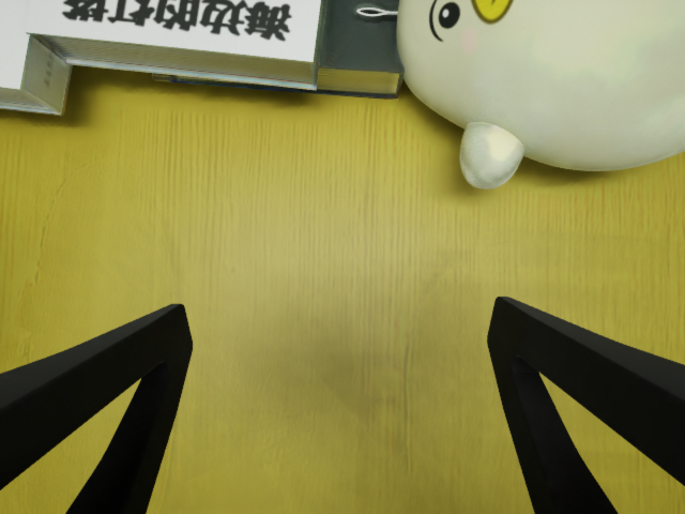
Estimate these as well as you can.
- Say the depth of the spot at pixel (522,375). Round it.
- 4 inches.
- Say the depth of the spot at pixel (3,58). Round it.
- 9 inches.
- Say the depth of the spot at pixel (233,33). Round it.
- 9 inches.
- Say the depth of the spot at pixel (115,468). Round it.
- 3 inches.
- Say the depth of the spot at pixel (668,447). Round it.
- 2 inches.
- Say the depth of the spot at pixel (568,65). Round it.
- 8 inches.
